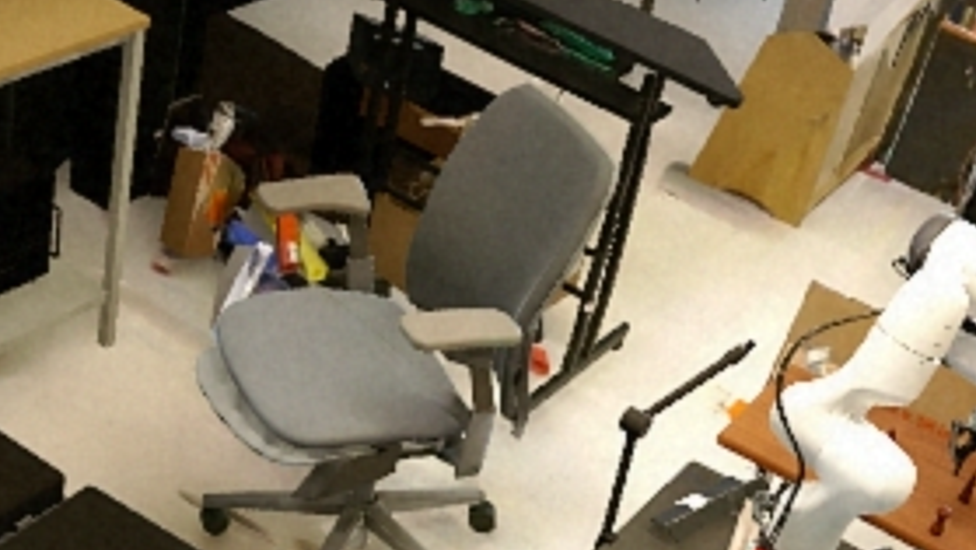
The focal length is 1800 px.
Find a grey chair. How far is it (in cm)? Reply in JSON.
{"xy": [320, 348], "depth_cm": 366.7}
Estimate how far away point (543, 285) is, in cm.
346.7
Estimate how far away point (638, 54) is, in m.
4.166
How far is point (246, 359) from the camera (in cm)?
360.0
